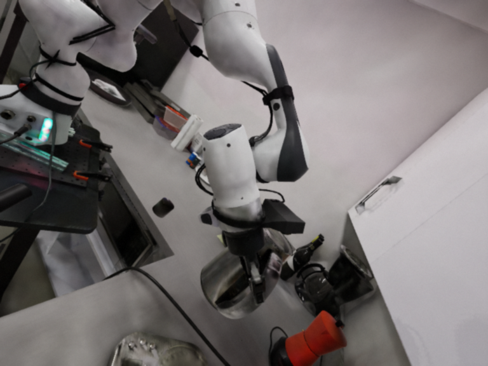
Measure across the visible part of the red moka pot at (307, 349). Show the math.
Real size ≈ 20.5 cm
Edge pixels: (287, 354), (343, 323)
Apparent size = √((343 - 287)² + (354 - 323)²) = 64 px
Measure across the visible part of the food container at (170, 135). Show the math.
Real size ≈ 16.5 cm
Edge pixels: (153, 123), (172, 137)
Apparent size = √((172 - 153)² + (137 - 123)²) = 24 px
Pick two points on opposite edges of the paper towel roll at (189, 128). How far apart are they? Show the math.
Real size ≈ 28.6 cm
Edge pixels: (175, 148), (198, 117)
Apparent size = √((198 - 175)² + (148 - 117)²) = 39 px
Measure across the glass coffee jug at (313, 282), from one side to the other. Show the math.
Real size ≈ 15.0 cm
Edge pixels: (304, 288), (328, 274)
Apparent size = √((328 - 304)² + (288 - 274)²) = 28 px
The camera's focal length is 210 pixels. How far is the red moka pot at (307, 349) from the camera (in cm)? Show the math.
Depth = focal length × real size / apparent size = 210 × 20.5 / 64 = 67.3 cm
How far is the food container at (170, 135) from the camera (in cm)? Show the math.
Depth = focal length × real size / apparent size = 210 × 16.5 / 24 = 144.4 cm
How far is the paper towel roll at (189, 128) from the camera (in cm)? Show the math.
Depth = focal length × real size / apparent size = 210 × 28.6 / 39 = 154.0 cm
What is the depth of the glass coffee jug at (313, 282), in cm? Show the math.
Depth = focal length × real size / apparent size = 210 × 15.0 / 28 = 112.5 cm
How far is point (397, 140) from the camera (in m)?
1.122
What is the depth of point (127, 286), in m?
0.540
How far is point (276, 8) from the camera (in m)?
1.472
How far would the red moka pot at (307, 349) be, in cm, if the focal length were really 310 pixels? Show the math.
Depth = focal length × real size / apparent size = 310 × 20.5 / 64 = 99.3 cm
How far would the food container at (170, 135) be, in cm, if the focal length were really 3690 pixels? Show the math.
Depth = focal length × real size / apparent size = 3690 × 16.5 / 24 = 2536.9 cm
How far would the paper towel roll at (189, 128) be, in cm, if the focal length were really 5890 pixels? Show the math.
Depth = focal length × real size / apparent size = 5890 × 28.6 / 39 = 4319.3 cm
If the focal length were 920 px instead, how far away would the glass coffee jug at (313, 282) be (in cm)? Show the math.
Depth = focal length × real size / apparent size = 920 × 15.0 / 28 = 492.9 cm
